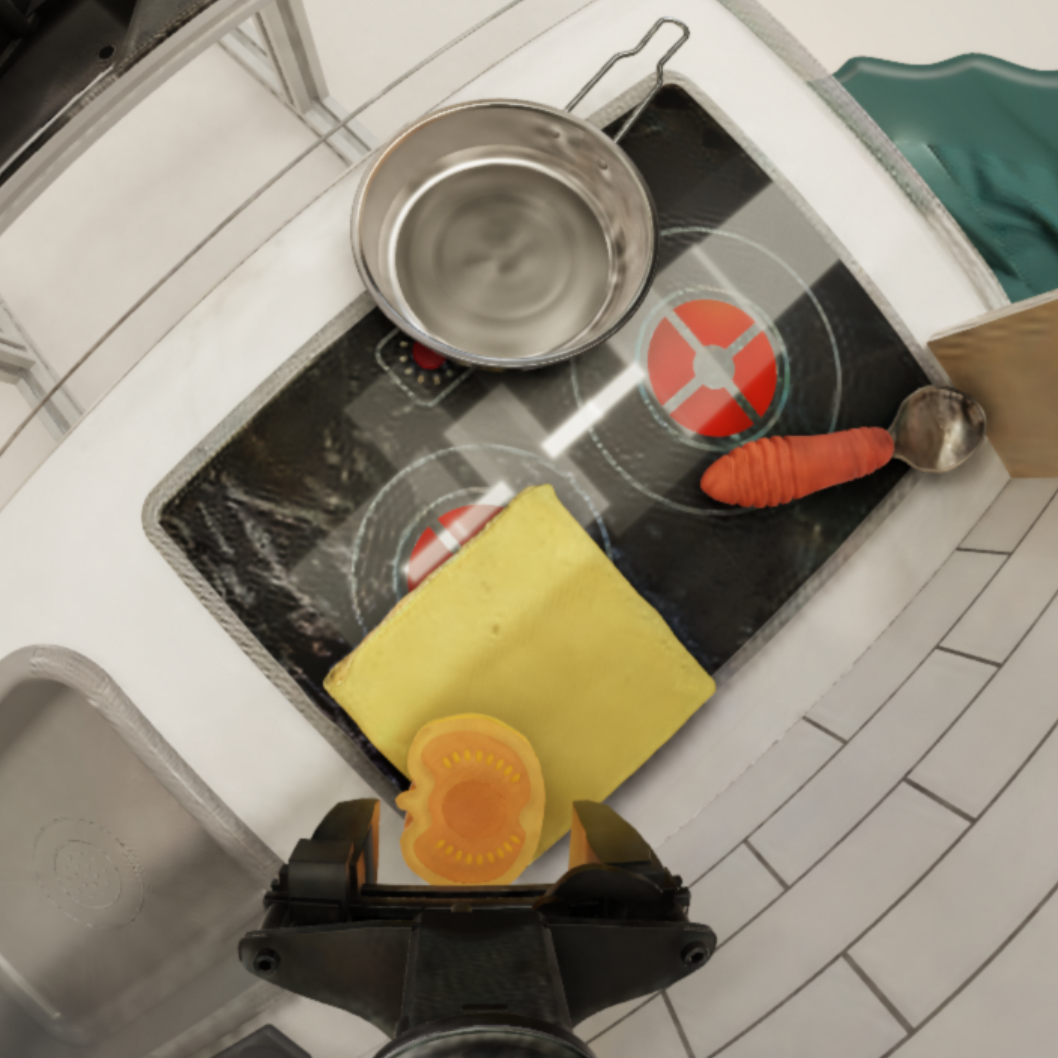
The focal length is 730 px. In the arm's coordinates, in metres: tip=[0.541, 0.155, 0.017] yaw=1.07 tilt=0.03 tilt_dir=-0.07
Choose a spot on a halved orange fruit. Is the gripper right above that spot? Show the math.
Halved orange fruit: pixel (481, 780)
Where the gripper would land: (470, 812)
Error right in the image ≈ 0.003 m
Error up in the image ≈ 0.011 m
Image right, in the arm's axes = (cos(yaw), sin(yaw)) = (cos(1.07), sin(1.07)) = (0.480, 0.877)
Image up, in the arm's axes = (-sin(yaw), cos(yaw)) = (-0.877, 0.480)
Move = error right · image right + error up · image up = 0.003 · (0.480, 0.877) + 0.011 · (-0.877, 0.480) = (-0.008, 0.008) m
Goal = tip + move = (0.541, 0.155) + (-0.008, 0.008) = (0.533, 0.163) m
Length of the move = √((-0.008)² + 0.008²) = 0.011 m
Lined up (within 0.02 m)? 0.011 < 0.02, so yes
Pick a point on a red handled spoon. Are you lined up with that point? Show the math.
Red handled spoon: pixel (806, 465)
Where the gripper would land: (470, 812)
Error right in the image ≈ 0.117 m
Error up in the image ≈ 0.110 m
Image right, in the arm's axes = (cos(yaw), sin(yaw)) = (cos(1.07), sin(1.07)) = (0.480, 0.877)
Image up, in the arm's axes = (-sin(yaw), cos(yaw)) = (-0.877, 0.480)
Move = error right · image right + error up · image up = 0.117 · (0.480, 0.877) + 0.110 · (-0.877, 0.480) = (-0.040, 0.155) m
Goal = tip + move = (0.541, 0.155) + (-0.040, 0.155) = (0.501, 0.310) m
Length of the move = √((-0.040)² + 0.155²) = 0.160 m
Lined up (within 0.02 m)? 0.160 ≥ 0.02, so no
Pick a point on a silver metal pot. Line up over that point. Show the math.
Silver metal pot: pixel (438, 245)
Where the gripper would land: (470, 812)
Error right in the image ≈ -0.011 m
Error up in the image ≈ 0.185 m
Image right, in the arm's axes = (cos(yaw), sin(yaw)) = (cos(1.07), sin(1.07)) = (0.480, 0.877)
Image up, in the arm's axes = (-sin(yaw), cos(yaw)) = (-0.877, 0.480)
Move = error right · image right + error up · image up = -0.011 · (0.480, 0.877) + 0.185 · (-0.877, 0.480) = (-0.168, 0.079) m
Goal = tip + move = (0.541, 0.155) + (-0.168, 0.079) = (0.373, 0.234) m
Length of the move = √((-0.168)² + 0.079²) = 0.186 m
Lined up to begin with (within 0.02 m)? 0.186 ≥ 0.02, so no
